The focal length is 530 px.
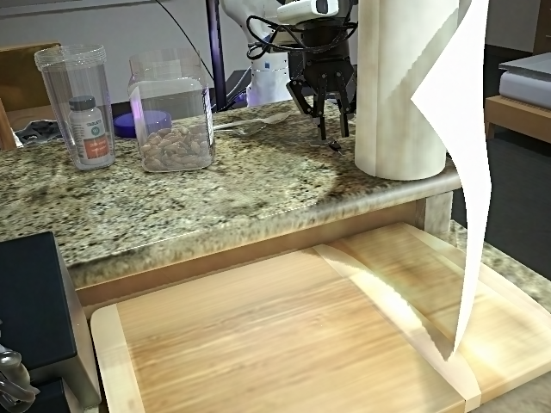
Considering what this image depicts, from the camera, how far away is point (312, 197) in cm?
72.1

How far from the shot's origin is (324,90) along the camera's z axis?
841 mm

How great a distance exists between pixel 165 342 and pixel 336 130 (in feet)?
1.708

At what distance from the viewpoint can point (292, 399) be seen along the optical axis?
51.8cm

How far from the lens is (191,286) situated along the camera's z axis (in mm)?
700

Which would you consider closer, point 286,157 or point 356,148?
point 356,148

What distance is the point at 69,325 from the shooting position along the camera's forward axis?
1.364 ft

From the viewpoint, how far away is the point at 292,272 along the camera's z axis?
2.350 ft

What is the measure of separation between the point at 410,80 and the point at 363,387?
0.387m

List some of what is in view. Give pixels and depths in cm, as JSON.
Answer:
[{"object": "white spoon", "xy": [271, 120], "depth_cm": 103.2}, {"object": "clear storage jar", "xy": [171, 95], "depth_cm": 77.3}, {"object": "white paper towel roll", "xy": [401, 40], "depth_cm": 66.6}, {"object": "clear plastic container", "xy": [93, 150], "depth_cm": 84.0}]

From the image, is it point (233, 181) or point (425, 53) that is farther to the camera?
point (233, 181)

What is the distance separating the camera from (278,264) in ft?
2.413

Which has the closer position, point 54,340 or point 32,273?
point 54,340

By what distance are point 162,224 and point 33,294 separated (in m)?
0.264

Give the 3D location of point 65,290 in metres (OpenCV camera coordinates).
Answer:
(-0.171, 0.068, 0.433)

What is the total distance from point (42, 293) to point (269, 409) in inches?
9.24

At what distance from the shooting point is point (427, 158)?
738mm

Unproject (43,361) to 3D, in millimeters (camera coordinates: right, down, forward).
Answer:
(-174, 116, 398)
